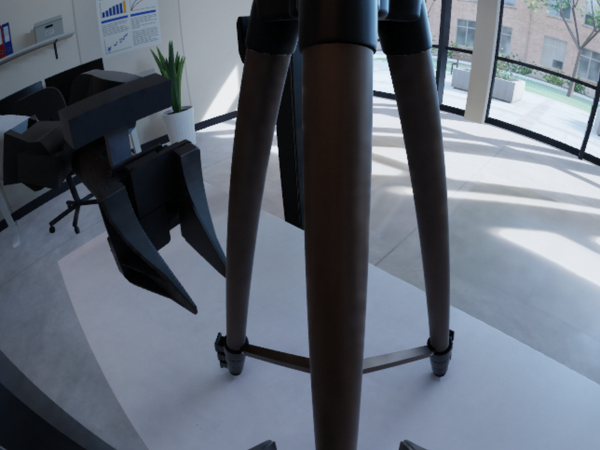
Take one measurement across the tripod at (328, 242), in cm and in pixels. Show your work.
Physical size ≈ 13.4 cm
Endpoints: (227, 236), (449, 251)
Size in the image = √((449 − 227)² + (251 − 236)²) = 223 px
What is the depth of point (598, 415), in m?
0.302
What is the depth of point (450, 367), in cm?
37.9
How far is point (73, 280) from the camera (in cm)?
48.9
